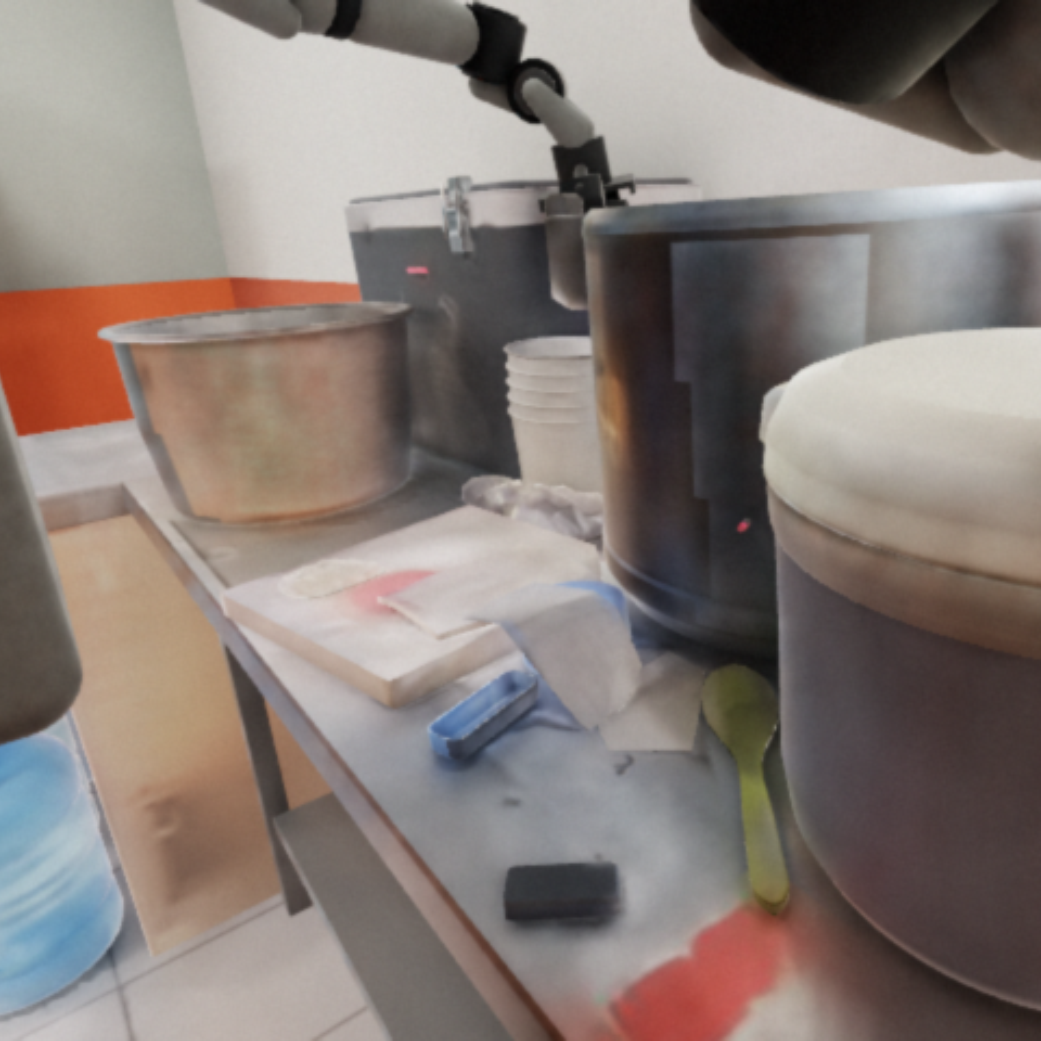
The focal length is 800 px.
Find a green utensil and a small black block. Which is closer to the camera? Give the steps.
Green utensil: at (740, 708), depth ≈ 52.3 cm
Small black block: at (601, 894), depth ≈ 37.3 cm
Depths: 37.3 < 52.3
Closer to the camera: small black block
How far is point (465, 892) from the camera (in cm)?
39.0
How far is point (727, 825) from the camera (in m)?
0.426
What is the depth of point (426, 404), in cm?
117.8
